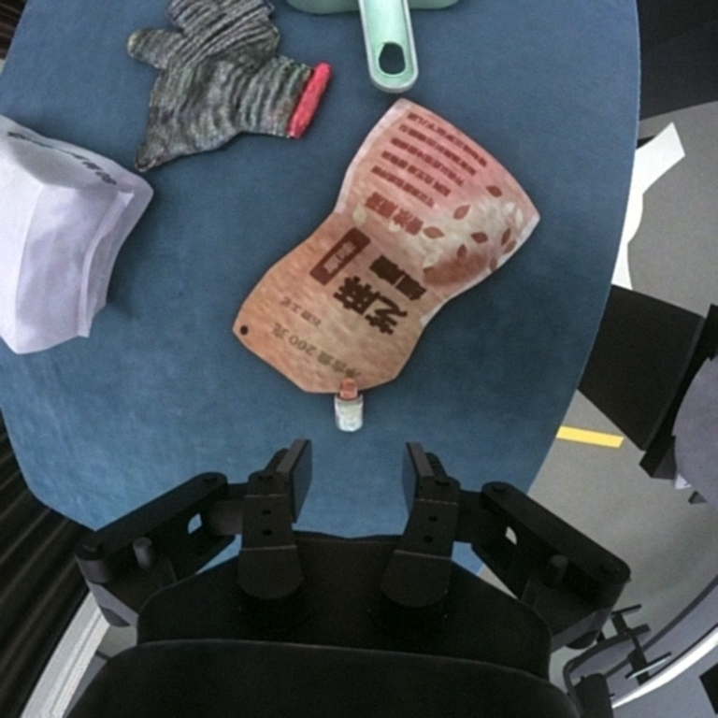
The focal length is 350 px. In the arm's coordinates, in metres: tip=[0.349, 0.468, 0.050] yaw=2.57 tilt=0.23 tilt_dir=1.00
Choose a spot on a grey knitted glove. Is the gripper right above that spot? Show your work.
Grey knitted glove: pixel (236, 85)
Where the gripper would land: (361, 389)
Error right in the image ≈ -0.075 m
Error up in the image ≈ 0.190 m
Image right, in the arm's axes = (cos(yaw), sin(yaw)) = (cos(2.57), sin(2.57)) = (-0.841, 0.541)
Image up, in the arm's axes = (-sin(yaw), cos(yaw)) = (-0.541, -0.841)
Move = error right × image right + error up × image up = -0.075 × (-0.841, 0.541) + 0.190 × (-0.541, -0.841) = (-0.040, -0.200) m
New position = tip + move = (0.349, 0.468) + (-0.040, -0.200) = (0.309, 0.268) m
Distance to move = √((-0.040)² + (-0.200)²) = 0.204 m
Lined up (within 0.02 m)? 0.204 ≥ 0.02, so no
